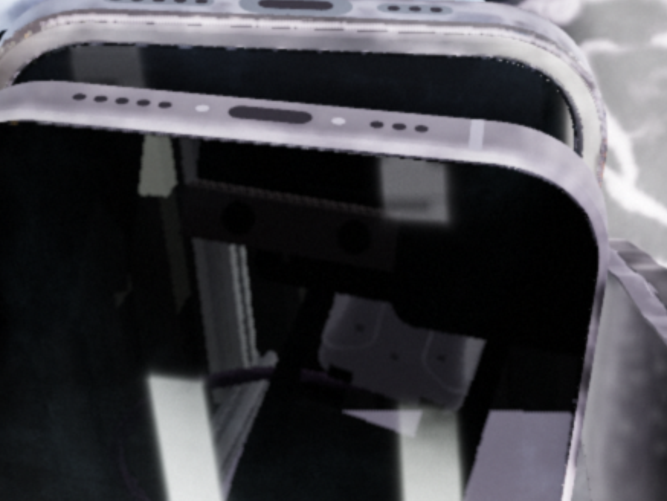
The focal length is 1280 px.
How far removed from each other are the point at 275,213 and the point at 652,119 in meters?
0.069

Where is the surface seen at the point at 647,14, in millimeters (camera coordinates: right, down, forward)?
(42, -31, 168)

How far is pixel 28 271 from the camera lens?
140 mm

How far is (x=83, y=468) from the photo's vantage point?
0.509 feet

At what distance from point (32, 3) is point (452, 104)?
0.172 feet

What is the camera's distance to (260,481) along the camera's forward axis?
152 millimetres

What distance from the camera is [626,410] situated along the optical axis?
126 mm

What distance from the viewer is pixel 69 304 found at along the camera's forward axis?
14.2 cm

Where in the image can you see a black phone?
(167,266)

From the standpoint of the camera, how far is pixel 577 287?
131mm

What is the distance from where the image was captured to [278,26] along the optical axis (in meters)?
0.145

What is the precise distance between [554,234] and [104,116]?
0.153 feet

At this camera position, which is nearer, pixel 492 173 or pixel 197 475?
pixel 492 173

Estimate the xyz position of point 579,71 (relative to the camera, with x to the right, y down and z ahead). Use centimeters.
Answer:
(2.9, -2.1, 14.8)

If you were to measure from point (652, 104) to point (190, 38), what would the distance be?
6.8 centimetres

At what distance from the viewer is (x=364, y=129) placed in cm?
12.8
